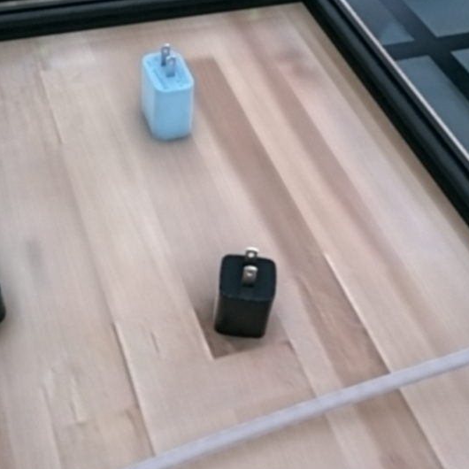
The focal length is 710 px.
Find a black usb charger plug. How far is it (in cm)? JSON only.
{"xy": [254, 303], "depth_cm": 37.7}
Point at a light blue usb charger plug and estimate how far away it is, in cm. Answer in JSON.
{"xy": [166, 111], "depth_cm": 48.4}
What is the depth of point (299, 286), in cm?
43.1
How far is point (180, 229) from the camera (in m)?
0.45
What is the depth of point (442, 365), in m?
0.37
